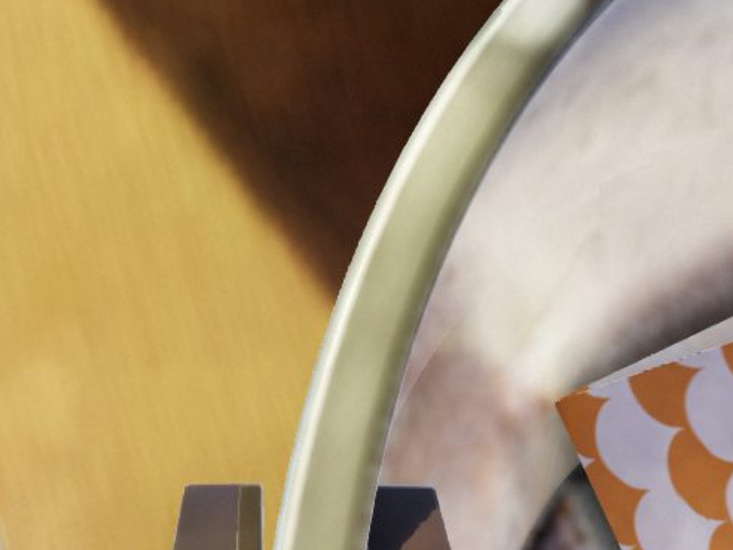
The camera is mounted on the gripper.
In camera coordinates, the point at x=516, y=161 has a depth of 159 millimetres.
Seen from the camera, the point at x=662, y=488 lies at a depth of 181 millimetres.
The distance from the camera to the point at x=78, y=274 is 179 millimetres.
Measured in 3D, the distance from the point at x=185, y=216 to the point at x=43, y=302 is 23 millimetres.
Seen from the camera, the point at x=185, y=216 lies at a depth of 186 millimetres.
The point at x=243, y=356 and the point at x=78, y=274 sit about 25 millimetres from each other.
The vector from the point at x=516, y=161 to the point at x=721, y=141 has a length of 41 millimetres.
